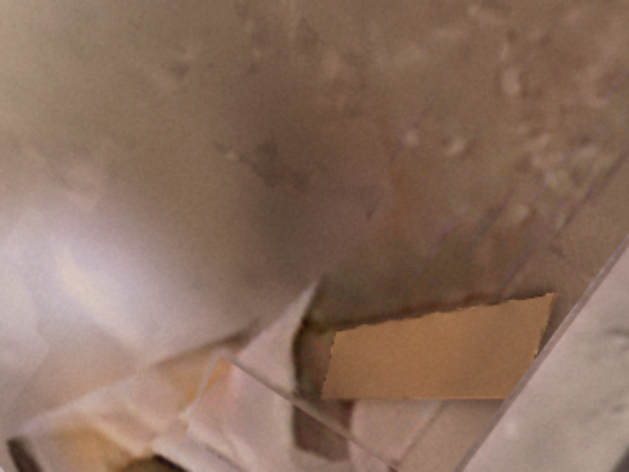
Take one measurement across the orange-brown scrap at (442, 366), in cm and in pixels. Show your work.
Real size ≈ 4.6 cm
Edges: (434, 313), (448, 398)
Size in pixels = √((448 − 434)² + (398 − 313)²) = 86 px
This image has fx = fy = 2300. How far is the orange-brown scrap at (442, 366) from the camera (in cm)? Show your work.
Distance = focal length × real size / size in pixels = 2300 × 4.6 / 86 = 123.0 cm
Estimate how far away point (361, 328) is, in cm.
123.8
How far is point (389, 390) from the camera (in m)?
1.23
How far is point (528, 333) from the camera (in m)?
1.20
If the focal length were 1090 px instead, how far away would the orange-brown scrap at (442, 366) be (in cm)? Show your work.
Distance = focal length × real size / size in pixels = 1090 × 4.6 / 86 = 58.3 cm
